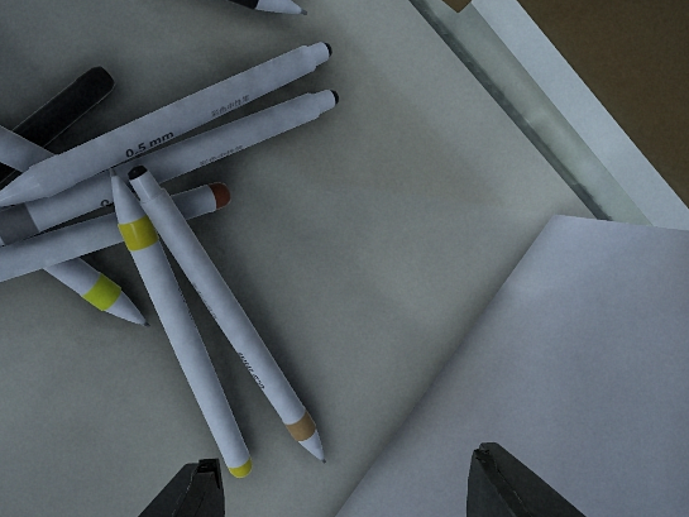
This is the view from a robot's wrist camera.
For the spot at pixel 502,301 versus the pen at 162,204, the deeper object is the spot at pixel 502,301.
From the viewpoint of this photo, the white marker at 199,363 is 21.3 centimeters away.
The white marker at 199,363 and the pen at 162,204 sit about 5.8 centimeters from each other.
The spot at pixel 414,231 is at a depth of 25.5 centimeters.
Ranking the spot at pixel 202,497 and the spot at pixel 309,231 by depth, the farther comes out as the spot at pixel 309,231.
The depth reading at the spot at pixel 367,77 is 23.8 centimeters.
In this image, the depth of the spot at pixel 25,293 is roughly 20.8 centimeters.
